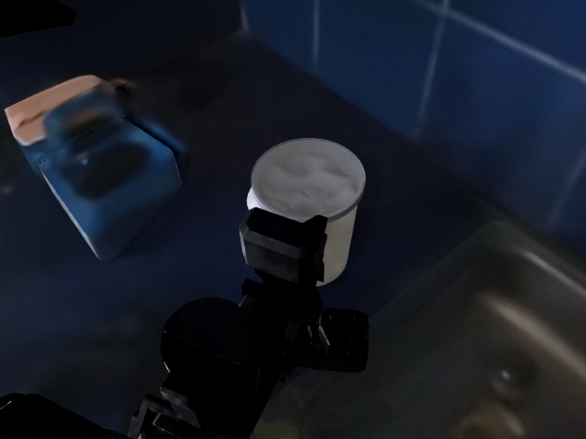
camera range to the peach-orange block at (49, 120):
688 mm
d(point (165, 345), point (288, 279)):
113 mm
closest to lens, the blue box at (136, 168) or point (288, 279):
Point (288, 279)
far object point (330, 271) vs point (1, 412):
Point (330, 271)
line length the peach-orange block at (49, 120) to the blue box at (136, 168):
125 mm
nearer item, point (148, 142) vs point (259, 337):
Point (259, 337)
